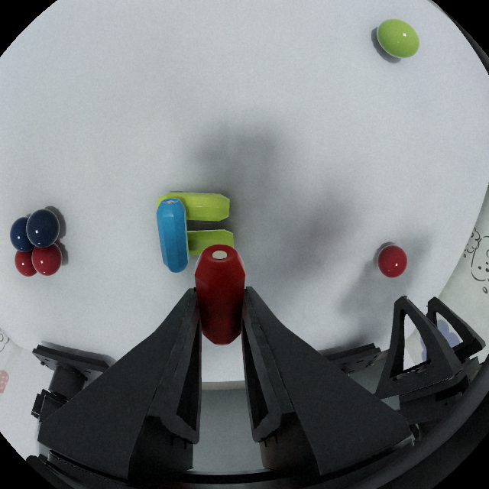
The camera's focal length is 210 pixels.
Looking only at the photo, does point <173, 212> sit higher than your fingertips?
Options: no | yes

yes

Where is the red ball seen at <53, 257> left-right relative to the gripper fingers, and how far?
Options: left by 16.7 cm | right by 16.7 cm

left by 16.7 cm

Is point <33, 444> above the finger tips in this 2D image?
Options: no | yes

no

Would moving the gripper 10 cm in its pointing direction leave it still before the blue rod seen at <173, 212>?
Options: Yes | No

No

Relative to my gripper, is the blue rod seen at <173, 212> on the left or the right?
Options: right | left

left

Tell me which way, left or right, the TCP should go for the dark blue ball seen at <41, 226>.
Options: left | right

left

